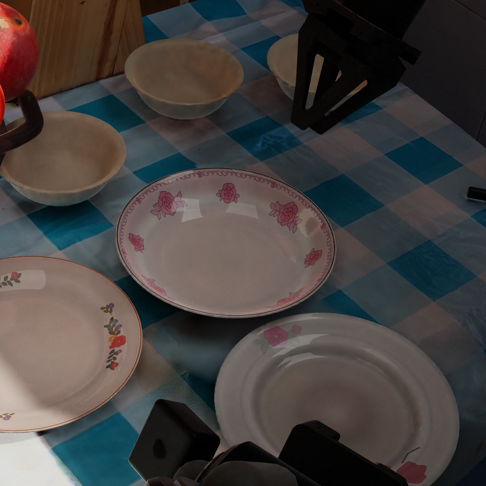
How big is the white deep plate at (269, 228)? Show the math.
Physical size ≈ 17.8 cm
Opposite edges: (115, 238), (336, 247)
Apparent size = √((336 − 115)² + (247 − 238)²) = 221 px
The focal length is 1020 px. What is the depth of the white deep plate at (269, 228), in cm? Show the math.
Depth = focal length × physical size ÷ apparent size = 1020 × 17.8 ÷ 221 = 82.2 cm
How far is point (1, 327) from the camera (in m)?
0.767
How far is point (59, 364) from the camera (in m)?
0.747
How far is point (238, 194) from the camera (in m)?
0.886
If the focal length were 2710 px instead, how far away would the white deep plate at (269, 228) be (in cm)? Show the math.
Depth = focal length × physical size ÷ apparent size = 2710 × 17.8 ÷ 221 = 218.3 cm
